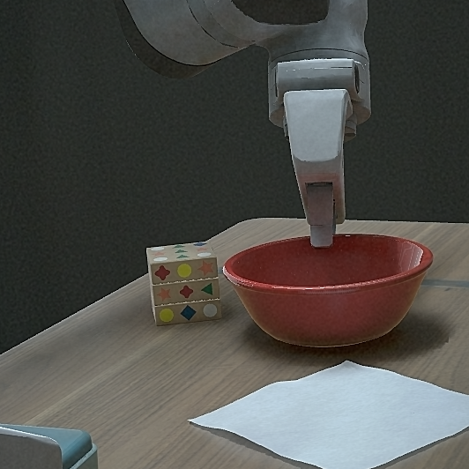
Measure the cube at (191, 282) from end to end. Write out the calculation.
Physical span ≈ 5.8 cm
Edges: (149, 287), (218, 280)
Apparent span = sqrt((218 - 149)^2 + (287 - 280)^2) = 69 px
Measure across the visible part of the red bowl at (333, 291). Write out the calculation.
Physical span ≈ 13.9 cm
Edges: (239, 298), (421, 283)
Apparent span = sqrt((421 - 239)^2 + (298 - 283)^2) = 183 px
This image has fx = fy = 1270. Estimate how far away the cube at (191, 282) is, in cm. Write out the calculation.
Depth = focal length * physical span / apparent span = 1270 * 5.8 / 69 = 106.8 cm
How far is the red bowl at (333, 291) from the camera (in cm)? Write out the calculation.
Depth = focal length * physical span / apparent span = 1270 * 13.9 / 183 = 96.5 cm
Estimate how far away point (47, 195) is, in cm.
292.1
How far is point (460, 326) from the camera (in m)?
1.00
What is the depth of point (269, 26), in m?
1.04
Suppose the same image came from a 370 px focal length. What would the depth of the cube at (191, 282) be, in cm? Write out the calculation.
Depth = focal length * physical span / apparent span = 370 * 5.8 / 69 = 31.1 cm
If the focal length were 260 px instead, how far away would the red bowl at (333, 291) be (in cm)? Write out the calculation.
Depth = focal length * physical span / apparent span = 260 * 13.9 / 183 = 19.7 cm
